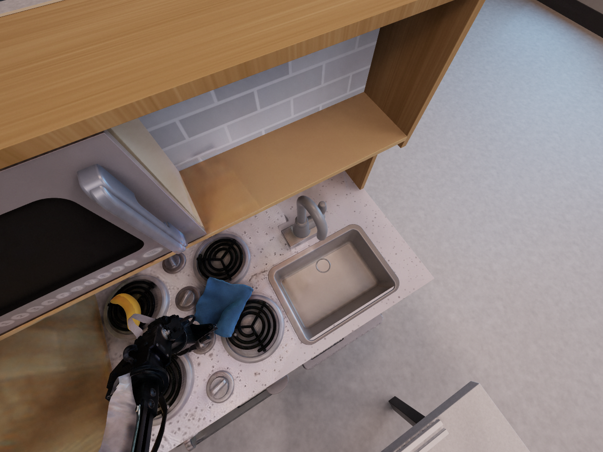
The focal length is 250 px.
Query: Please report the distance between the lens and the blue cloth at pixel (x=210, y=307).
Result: 21.1 inches
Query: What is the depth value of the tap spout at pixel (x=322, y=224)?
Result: 16.7 inches
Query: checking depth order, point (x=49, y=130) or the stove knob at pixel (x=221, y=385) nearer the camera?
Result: Point (x=49, y=130)
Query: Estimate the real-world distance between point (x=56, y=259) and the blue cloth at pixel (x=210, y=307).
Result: 12.6 inches
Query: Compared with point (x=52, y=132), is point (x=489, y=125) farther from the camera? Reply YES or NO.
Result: YES
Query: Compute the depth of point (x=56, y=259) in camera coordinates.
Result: 10.0 inches
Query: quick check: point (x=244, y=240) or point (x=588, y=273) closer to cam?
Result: Point (x=244, y=240)
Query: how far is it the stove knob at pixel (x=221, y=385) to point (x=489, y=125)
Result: 77.0 inches
